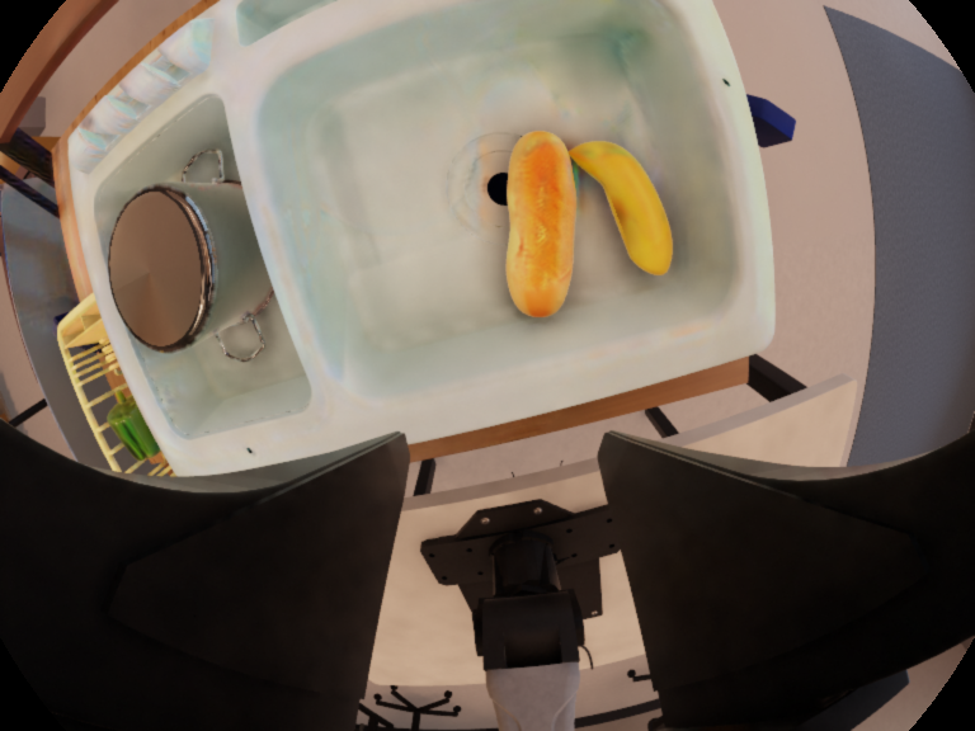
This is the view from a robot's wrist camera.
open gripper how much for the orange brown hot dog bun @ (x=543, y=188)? 33 mm
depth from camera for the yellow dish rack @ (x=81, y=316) 185 mm
